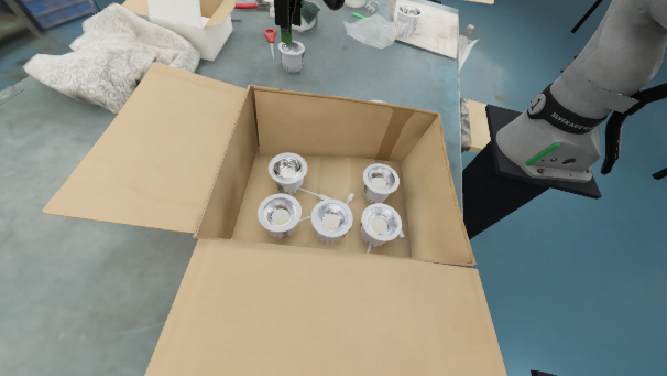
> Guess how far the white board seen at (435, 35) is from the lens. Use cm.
85.5 centimetres.
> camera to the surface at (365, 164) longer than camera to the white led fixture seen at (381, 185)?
Yep.
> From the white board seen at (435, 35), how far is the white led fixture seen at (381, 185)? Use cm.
71.4 centimetres.
